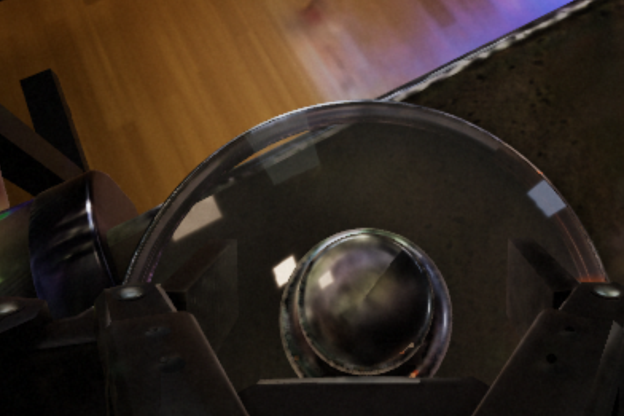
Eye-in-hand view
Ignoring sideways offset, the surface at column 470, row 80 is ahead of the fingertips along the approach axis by 12.0 cm.
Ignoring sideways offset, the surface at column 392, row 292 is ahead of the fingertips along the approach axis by 1.5 cm.
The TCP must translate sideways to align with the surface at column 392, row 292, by 0.7 cm right.
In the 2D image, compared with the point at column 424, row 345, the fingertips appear higher.
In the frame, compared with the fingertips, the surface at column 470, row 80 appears higher.
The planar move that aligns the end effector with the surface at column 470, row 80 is 4.8 cm right and 5.3 cm up.
